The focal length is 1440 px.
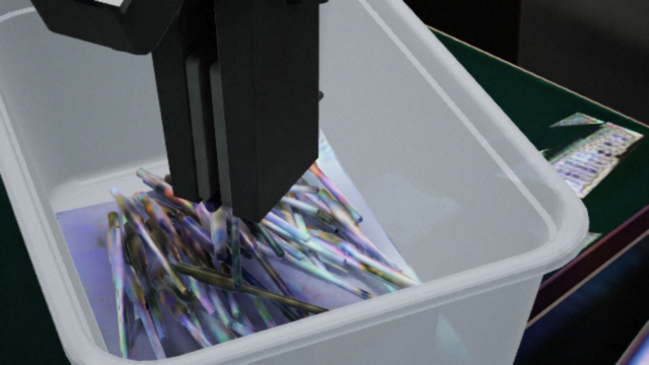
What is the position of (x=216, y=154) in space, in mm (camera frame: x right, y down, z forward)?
(-24, -6, 315)

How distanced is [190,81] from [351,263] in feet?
0.341

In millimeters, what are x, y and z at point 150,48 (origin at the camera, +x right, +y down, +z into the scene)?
(-31, -24, 255)

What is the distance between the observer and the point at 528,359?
14.99 inches

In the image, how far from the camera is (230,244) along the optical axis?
1.288 feet

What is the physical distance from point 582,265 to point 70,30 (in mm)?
193

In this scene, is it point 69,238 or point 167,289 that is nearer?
point 167,289

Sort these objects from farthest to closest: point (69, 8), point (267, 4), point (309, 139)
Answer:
point (309, 139) > point (267, 4) > point (69, 8)

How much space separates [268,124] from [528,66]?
92.3 centimetres

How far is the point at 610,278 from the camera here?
40.6 centimetres

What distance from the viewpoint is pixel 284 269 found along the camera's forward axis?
0.395 meters

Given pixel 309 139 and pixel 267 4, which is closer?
pixel 267 4

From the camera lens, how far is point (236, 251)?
0.379m

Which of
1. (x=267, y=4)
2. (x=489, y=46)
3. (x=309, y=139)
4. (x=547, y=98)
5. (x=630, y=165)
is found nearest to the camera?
(x=267, y=4)

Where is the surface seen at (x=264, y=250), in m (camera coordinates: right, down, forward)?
(-0.016, 0.019, 0.392)

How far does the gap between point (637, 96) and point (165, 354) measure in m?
0.823

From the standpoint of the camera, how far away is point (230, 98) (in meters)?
0.297

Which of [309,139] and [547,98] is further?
[547,98]

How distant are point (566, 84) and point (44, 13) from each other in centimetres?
95.8

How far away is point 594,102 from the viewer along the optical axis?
1.522ft

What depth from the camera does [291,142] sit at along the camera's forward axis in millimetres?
317

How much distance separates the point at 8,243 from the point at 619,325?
0.174m

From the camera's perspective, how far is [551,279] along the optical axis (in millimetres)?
394
